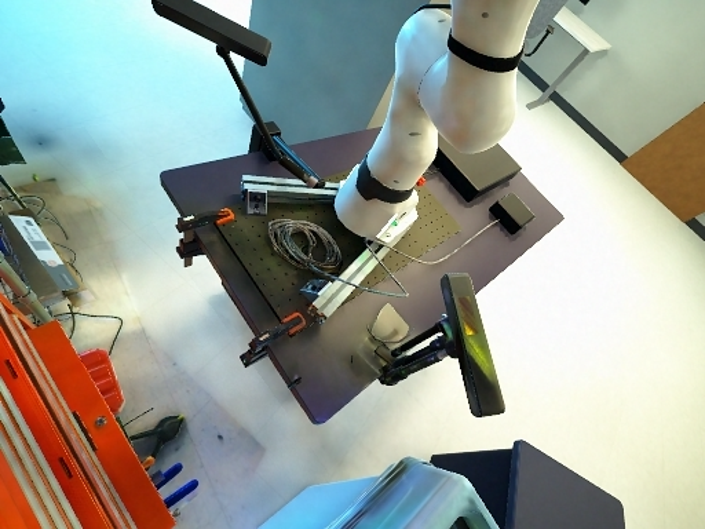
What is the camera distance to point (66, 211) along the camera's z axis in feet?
4.305

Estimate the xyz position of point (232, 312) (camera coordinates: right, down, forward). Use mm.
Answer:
(-491, 194, 1362)

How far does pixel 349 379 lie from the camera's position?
629 mm

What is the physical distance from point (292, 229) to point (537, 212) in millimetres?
954

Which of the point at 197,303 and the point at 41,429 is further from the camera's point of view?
the point at 197,303

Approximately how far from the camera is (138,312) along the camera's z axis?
1231 millimetres

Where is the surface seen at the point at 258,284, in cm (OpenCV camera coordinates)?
(-18.1, 3.8, 64.1)

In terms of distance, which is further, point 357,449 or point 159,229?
point 159,229

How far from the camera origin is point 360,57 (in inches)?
50.16

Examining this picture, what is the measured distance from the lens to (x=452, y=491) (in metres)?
0.494

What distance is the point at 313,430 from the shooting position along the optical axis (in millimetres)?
1257

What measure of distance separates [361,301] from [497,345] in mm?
1386

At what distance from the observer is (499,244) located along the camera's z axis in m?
1.025

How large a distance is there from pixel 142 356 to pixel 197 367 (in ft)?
0.606

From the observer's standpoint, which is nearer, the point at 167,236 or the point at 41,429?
the point at 41,429

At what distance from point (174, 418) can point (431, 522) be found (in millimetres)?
948

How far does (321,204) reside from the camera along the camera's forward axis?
2.636 feet
